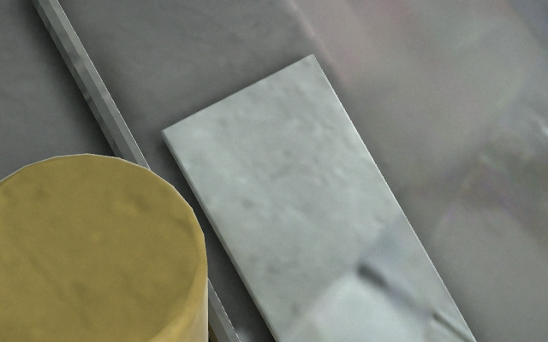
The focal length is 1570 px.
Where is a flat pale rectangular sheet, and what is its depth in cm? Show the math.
Location: (263, 177)
Edges: (241, 278), (392, 194)
Apparent size = √((392 - 241)² + (278 - 194)²) = 173 px
True size ≈ 5.5 cm
Distance = focal length × true size / apparent size = 1570 × 5.5 / 173 = 49.9 cm
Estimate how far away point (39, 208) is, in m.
0.40
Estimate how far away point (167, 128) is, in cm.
49.3
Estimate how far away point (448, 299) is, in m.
0.46
